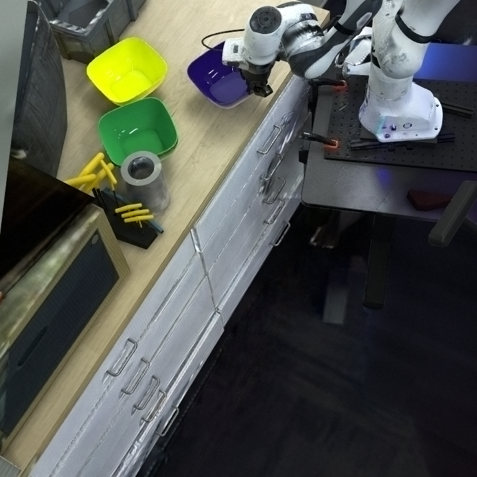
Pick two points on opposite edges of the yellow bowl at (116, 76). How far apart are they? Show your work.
Physical size ≈ 19.5 cm
Edges: (101, 92), (154, 50)
Size in pixels = √((154 − 101)² + (92 − 50)²) = 68 px
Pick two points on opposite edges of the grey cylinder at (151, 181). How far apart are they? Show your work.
Physical size ≈ 10.2 cm
Edges: (127, 190), (165, 177)
Size in pixels = √((165 − 127)² + (190 − 177)²) = 40 px
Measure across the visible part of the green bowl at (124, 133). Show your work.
Physical size ≈ 19.8 cm
Edges: (103, 145), (171, 118)
Size in pixels = √((171 − 103)² + (145 − 118)²) = 73 px
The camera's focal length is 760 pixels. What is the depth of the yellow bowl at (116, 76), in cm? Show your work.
Depth = focal length × physical size ÷ size in pixels = 760 × 19.5 ÷ 68 = 217.9 cm
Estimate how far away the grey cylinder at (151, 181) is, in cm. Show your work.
Depth = focal length × physical size ÷ size in pixels = 760 × 10.2 ÷ 40 = 193.8 cm
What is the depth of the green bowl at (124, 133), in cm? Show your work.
Depth = focal length × physical size ÷ size in pixels = 760 × 19.8 ÷ 73 = 206.1 cm
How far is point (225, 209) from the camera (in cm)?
219.4
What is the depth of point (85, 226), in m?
1.67
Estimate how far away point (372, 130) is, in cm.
211.2
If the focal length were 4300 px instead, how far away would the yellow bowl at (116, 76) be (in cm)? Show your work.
Depth = focal length × physical size ÷ size in pixels = 4300 × 19.5 ÷ 68 = 1233.1 cm
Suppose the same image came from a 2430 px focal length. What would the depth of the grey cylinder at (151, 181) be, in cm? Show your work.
Depth = focal length × physical size ÷ size in pixels = 2430 × 10.2 ÷ 40 = 619.6 cm
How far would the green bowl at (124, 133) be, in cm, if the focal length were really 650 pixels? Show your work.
Depth = focal length × physical size ÷ size in pixels = 650 × 19.8 ÷ 73 = 176.3 cm
